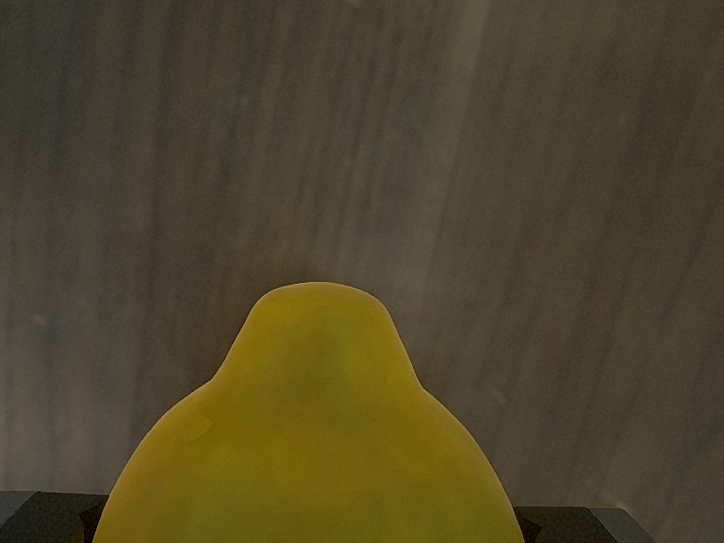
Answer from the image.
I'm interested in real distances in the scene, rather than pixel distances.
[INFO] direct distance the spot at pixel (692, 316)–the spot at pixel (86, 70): 13.7 cm.
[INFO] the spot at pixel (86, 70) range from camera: 11.8 cm.
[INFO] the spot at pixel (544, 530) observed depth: 7.6 cm.
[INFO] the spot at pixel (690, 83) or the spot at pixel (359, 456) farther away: The spot at pixel (690, 83).
